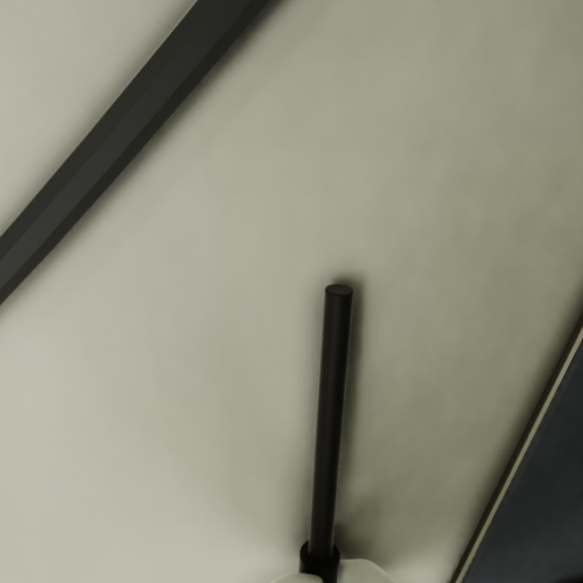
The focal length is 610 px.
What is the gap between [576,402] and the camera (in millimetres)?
66

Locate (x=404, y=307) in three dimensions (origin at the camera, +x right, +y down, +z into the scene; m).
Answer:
(0.012, 0.002, 0.065)

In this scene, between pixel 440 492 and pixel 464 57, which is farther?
pixel 440 492

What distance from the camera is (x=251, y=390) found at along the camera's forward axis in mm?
70

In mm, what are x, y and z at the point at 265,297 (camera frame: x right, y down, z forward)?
(-3, 1, 65)

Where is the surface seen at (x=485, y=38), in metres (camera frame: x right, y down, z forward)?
(0.017, -0.023, 0.053)

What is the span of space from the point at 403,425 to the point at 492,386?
0.037 feet

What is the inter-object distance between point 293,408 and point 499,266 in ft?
0.093

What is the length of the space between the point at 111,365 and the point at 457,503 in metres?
0.046

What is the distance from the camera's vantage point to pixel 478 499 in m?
0.077

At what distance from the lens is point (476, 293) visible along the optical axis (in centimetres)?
6.4

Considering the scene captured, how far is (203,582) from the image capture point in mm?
85

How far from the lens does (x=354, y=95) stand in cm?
5.6

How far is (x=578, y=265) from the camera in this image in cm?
6.3

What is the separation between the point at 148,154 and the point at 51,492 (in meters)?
0.046

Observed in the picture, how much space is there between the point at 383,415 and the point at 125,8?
50 mm

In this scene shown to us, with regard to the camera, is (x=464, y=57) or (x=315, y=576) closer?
(x=464, y=57)

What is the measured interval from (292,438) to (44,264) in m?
0.034

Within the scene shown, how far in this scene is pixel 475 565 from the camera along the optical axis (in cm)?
7.7

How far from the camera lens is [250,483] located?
0.251ft

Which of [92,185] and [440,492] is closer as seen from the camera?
[92,185]
